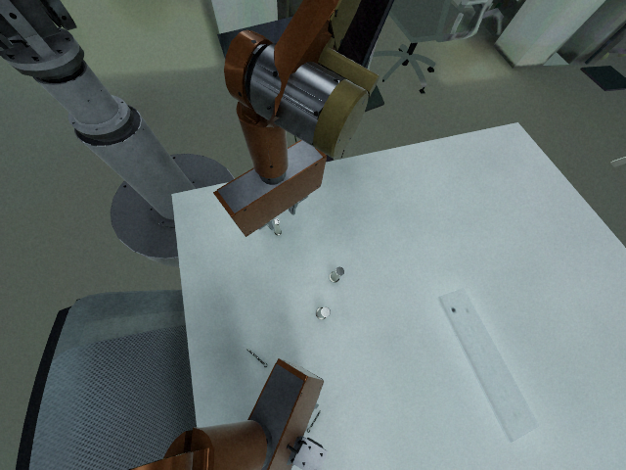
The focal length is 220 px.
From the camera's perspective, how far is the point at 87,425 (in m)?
0.31

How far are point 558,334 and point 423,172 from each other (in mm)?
525

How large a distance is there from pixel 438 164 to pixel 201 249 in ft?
2.44

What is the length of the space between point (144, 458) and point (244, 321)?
0.25m

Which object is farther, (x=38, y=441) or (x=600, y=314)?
(x=600, y=314)

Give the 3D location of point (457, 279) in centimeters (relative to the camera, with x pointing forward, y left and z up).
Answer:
(55.7, -36.9, -11.4)

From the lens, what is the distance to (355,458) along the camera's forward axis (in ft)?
1.32

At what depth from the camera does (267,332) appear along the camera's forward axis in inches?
18.40

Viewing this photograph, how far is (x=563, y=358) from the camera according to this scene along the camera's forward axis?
1.669ft

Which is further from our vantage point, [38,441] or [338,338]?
[338,338]

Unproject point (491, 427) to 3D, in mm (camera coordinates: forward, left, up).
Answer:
(443, -363, -391)

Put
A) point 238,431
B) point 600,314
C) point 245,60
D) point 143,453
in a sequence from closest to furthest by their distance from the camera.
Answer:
point 245,60 < point 238,431 < point 143,453 < point 600,314

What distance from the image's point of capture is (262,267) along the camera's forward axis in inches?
20.42

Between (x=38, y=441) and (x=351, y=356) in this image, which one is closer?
(x=38, y=441)

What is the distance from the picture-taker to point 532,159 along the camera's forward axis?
0.75 metres

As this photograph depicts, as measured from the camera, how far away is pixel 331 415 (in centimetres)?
42.4

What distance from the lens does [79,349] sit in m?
0.33

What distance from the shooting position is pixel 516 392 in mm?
468

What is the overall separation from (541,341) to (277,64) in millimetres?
772

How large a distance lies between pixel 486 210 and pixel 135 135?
1.02 m

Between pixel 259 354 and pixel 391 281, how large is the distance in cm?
34.4

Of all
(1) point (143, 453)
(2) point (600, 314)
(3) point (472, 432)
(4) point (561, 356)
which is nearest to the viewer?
(1) point (143, 453)

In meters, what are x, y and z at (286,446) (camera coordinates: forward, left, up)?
(0.236, 0.029, -0.229)
